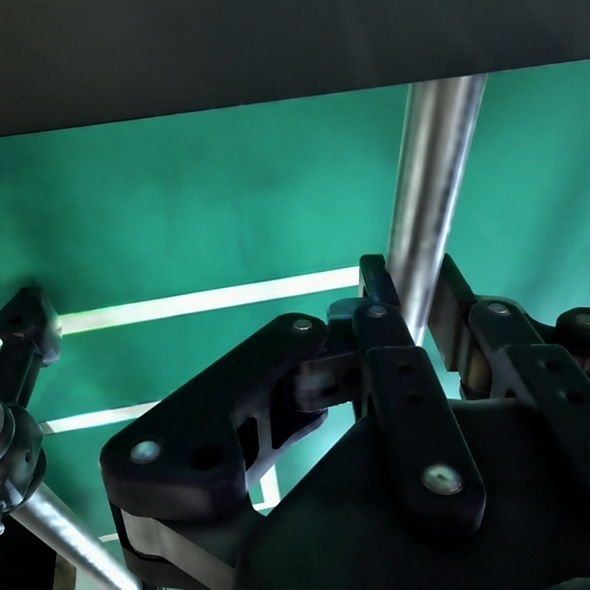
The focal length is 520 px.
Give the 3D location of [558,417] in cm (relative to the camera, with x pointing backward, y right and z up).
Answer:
(-8.2, 4.2, -1.9)

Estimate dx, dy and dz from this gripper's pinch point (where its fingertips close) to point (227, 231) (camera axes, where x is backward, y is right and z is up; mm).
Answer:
(-56, -65, 23)

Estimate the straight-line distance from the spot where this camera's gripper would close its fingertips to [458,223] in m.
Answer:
0.095

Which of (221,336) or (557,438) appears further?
(221,336)

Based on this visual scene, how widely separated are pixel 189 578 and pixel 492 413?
0.060 metres

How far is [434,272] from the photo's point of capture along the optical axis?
0.474ft

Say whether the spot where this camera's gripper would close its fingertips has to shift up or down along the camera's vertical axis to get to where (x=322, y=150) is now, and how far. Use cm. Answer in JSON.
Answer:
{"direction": "up", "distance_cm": 5.3}

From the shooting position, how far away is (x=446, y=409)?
0.085 meters

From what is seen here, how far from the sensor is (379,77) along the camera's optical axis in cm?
6.9

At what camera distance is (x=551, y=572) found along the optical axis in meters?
0.066

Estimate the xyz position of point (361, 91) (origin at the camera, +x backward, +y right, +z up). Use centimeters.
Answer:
(-19.0, 2.4, 7.4)

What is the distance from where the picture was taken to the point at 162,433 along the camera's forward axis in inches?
3.47

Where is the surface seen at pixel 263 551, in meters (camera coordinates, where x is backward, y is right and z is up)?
(-0.070, -0.004, -0.035)

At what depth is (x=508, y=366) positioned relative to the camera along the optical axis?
0.328 feet

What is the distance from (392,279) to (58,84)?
10.6 cm

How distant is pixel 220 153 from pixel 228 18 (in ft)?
0.460

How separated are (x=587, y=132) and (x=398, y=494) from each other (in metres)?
0.212

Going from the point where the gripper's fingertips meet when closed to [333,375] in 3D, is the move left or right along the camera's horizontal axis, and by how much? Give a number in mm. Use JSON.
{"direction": "left", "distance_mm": 26}

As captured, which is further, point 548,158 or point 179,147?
point 548,158

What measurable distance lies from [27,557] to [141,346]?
444 mm

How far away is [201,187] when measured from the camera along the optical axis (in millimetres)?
207

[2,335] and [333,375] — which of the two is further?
[2,335]

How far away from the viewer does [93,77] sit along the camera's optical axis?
0.205 ft

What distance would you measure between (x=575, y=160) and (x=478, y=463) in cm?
20.0

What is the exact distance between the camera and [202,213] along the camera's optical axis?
0.217 meters

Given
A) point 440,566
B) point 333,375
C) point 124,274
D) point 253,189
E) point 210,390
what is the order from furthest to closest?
point 124,274 → point 253,189 → point 333,375 → point 210,390 → point 440,566

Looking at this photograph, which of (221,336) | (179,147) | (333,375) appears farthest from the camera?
(221,336)
